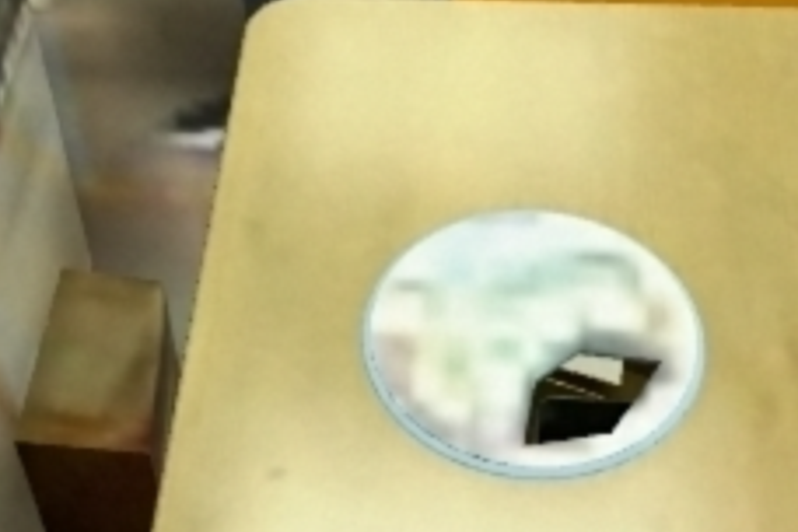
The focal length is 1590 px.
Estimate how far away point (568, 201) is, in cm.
47.4
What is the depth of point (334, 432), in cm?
42.3
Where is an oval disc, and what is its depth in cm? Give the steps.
Position in the image: (477, 383)
Edges: (371, 341), (695, 341)
Span in the image = 695 - 371 = 324 px
True span ≈ 8.9 cm
Depth = focal length · true span / span in the image = 1590 · 8.9 / 324 = 43.7 cm
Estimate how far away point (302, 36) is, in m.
0.526
